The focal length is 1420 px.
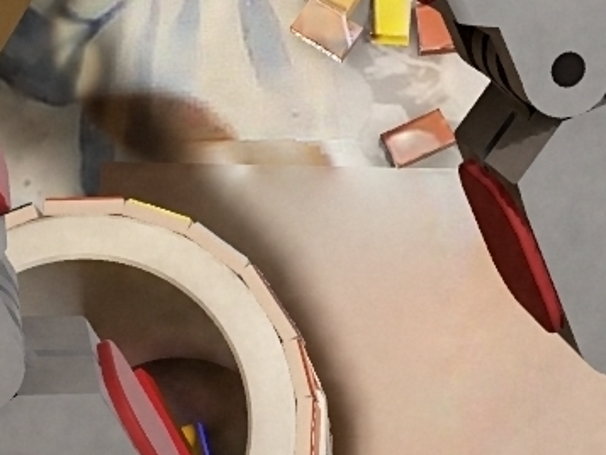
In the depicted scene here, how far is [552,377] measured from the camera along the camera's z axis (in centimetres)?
44.8

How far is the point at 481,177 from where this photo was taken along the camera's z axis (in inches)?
9.84

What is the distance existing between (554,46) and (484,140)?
31 mm

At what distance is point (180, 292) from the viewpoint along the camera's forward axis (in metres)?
0.33

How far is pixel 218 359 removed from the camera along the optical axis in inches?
17.00

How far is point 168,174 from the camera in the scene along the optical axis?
475 mm

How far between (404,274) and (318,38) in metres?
0.09

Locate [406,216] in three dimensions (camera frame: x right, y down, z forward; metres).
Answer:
(0.034, -0.004, 0.465)

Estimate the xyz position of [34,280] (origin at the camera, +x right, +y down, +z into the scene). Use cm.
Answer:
(-6.2, 1.2, 33.3)

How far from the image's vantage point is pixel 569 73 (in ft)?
0.75

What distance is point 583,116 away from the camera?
234mm

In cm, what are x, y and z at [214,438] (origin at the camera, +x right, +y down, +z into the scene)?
(-2.7, 6.5, 43.9)

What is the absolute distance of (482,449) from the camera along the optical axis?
0.44 m

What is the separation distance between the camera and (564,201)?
0.24 metres
